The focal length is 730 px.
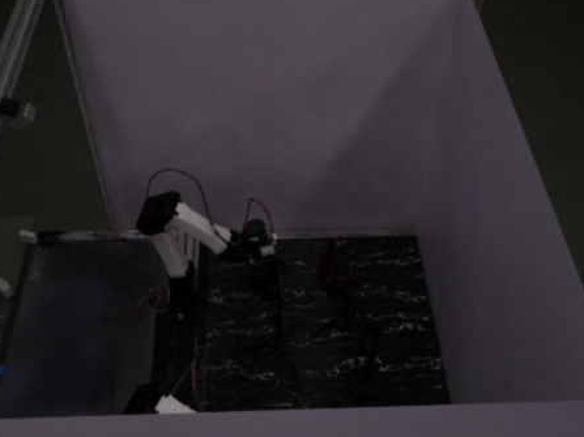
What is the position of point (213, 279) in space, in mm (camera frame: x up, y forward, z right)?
(-198, 2357, -253)

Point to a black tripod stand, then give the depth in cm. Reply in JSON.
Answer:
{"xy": [260, 279], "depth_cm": 189.3}

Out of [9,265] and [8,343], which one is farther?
[9,265]

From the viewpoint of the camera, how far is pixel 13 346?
7.134ft

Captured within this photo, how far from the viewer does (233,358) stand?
7.069ft

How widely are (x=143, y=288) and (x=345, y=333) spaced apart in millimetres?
659

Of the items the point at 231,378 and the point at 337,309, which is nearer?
the point at 231,378

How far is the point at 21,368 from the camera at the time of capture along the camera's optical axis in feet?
6.96

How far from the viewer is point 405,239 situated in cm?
249.0

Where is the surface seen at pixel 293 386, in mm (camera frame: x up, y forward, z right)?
(-485, 2091, 4)

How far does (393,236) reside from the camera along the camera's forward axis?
2498 mm

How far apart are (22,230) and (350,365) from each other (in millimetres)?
1182

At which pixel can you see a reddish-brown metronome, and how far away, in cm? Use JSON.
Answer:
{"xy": [329, 291], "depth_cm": 230.5}

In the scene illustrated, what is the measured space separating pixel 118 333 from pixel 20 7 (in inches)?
39.82

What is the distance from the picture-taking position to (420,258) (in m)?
2.43

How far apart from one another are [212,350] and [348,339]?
410 millimetres

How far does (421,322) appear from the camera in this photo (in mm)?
2252

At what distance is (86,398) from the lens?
2056mm
